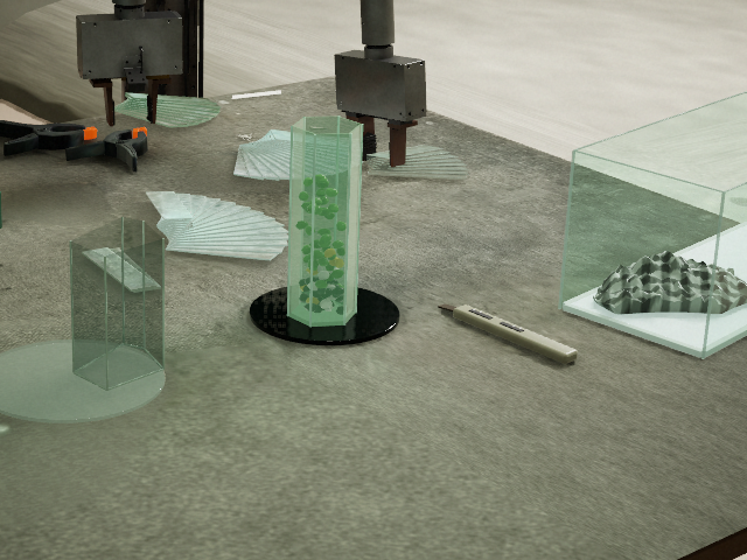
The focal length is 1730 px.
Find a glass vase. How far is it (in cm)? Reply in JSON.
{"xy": [332, 170], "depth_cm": 191.8}
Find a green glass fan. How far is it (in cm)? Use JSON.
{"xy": [430, 163], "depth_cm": 256.3}
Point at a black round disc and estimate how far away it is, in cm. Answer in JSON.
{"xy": [363, 329], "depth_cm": 198.2}
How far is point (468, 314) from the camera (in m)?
2.022
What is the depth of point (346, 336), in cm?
196.2
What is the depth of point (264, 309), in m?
2.025
